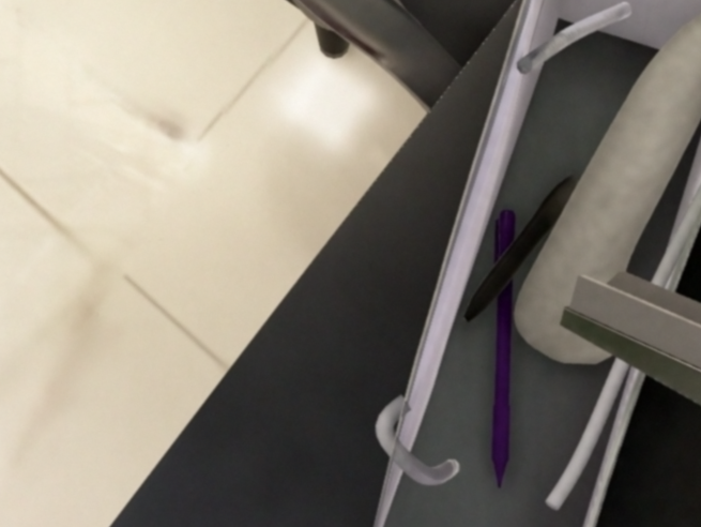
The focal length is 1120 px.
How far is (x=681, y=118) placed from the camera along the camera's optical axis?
494 mm

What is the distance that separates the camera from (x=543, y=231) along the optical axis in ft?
1.878

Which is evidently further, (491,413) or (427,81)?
(427,81)

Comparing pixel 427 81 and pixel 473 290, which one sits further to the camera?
pixel 427 81

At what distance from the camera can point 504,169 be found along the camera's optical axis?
58.0 centimetres

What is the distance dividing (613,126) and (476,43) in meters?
0.410

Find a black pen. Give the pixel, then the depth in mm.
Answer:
[549,207], 573 mm

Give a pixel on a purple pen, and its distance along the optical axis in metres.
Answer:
[505, 309], 0.570 metres

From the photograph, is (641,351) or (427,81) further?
(427,81)

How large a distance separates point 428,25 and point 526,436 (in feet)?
1.478

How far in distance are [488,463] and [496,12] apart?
1.528 ft

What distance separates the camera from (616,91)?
59.1cm

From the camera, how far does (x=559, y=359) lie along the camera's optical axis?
1.821 ft

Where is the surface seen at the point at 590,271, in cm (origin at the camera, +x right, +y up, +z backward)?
(11.5, -0.4, -52.7)

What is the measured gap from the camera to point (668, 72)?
487 millimetres

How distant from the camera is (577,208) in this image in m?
0.525

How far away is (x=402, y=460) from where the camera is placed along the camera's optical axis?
37.1cm

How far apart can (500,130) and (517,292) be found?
0.535ft

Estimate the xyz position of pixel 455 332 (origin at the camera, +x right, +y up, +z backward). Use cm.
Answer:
(5.5, -3.6, -58.0)
